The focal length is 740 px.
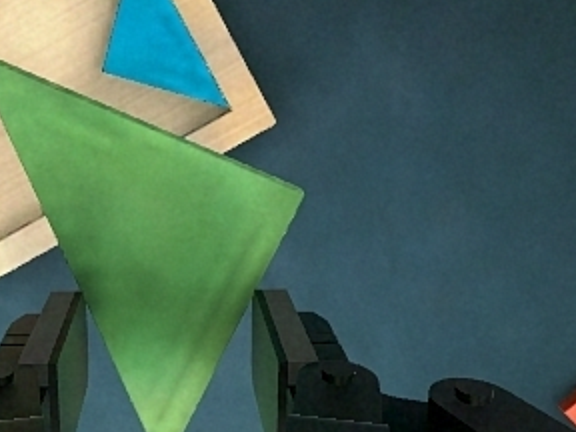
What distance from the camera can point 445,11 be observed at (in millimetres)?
206

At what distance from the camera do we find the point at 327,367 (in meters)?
0.115

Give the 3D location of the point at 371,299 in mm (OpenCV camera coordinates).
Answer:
(24, 24, 226)

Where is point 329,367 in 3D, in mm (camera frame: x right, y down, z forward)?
(6, 23, 115)

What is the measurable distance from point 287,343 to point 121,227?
0.137 feet

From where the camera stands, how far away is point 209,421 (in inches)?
8.99

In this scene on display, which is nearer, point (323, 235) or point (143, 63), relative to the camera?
point (143, 63)

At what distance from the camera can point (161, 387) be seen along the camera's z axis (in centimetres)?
15.8

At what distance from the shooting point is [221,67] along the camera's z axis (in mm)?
191

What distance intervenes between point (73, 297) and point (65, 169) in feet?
0.086

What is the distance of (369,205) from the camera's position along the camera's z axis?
21.8 cm

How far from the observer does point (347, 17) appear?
0.202m

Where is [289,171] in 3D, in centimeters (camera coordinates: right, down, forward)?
(0.0, -1.3, 21.1)

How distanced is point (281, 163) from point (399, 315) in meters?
0.060

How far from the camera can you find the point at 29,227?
0.633ft

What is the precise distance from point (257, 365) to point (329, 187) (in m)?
0.076

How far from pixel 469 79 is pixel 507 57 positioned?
0.038ft

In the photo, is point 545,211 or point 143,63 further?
point 545,211

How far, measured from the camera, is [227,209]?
148 mm

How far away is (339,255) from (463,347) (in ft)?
0.162
